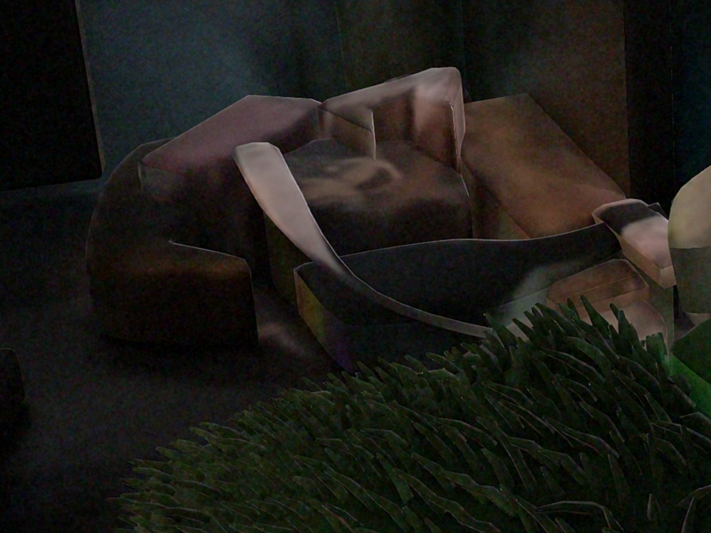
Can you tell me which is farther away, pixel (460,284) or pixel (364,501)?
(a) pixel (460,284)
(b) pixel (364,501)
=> a
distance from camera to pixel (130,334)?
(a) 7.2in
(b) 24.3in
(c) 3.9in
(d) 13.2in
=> b
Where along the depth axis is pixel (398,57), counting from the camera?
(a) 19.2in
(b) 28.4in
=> b
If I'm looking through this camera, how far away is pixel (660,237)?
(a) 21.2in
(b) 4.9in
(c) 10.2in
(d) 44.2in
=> a
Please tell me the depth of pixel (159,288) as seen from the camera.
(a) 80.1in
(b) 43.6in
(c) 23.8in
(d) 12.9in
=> c
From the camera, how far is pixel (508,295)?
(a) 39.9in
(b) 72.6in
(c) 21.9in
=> c
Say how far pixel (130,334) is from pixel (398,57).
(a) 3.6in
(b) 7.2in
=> b
